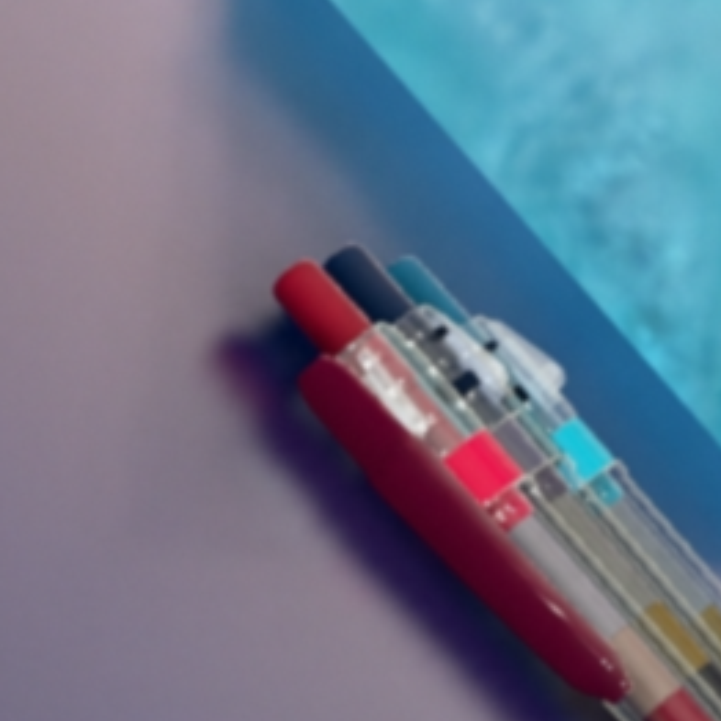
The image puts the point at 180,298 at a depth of 57.4 centimetres.
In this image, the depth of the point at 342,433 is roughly 57.8 centimetres.
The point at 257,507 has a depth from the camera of 54.6 centimetres.
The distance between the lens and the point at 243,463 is 55.2 centimetres.
